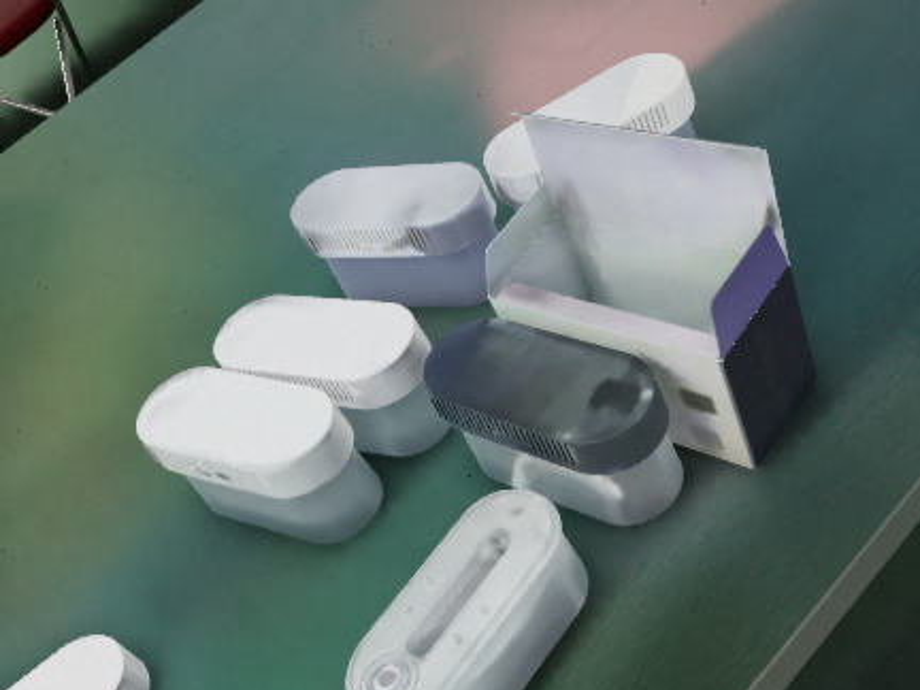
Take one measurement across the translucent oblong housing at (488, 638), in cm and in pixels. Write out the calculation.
Real size ≈ 9.0 cm
Endpoints: (411, 577), (534, 674)
Size in the image = √((534 - 411)² + (674 - 577)²) = 157 px
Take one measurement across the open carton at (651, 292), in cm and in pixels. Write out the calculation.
Real size ≈ 19.7 cm
Endpoints: (486, 268), (802, 315)
Size in the image = √((802 - 486)² + (315 - 268)²) = 319 px
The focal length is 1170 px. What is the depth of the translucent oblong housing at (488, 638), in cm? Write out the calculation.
Distance from the camera = focal length · real size / size in the image = 1170 · 9.0 / 157 = 67.1 cm
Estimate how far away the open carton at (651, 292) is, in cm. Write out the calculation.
Distance from the camera = focal length · real size / size in the image = 1170 · 19.7 / 319 = 72.3 cm
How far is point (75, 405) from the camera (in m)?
0.992
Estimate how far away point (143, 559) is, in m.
0.842
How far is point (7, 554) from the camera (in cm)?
89.5
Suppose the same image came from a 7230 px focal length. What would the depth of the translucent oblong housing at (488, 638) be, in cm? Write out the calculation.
Distance from the camera = focal length · real size / size in the image = 7230 · 9.0 / 157 = 414.5 cm
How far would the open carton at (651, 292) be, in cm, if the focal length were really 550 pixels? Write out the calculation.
Distance from the camera = focal length · real size / size in the image = 550 · 19.7 / 319 = 34.0 cm
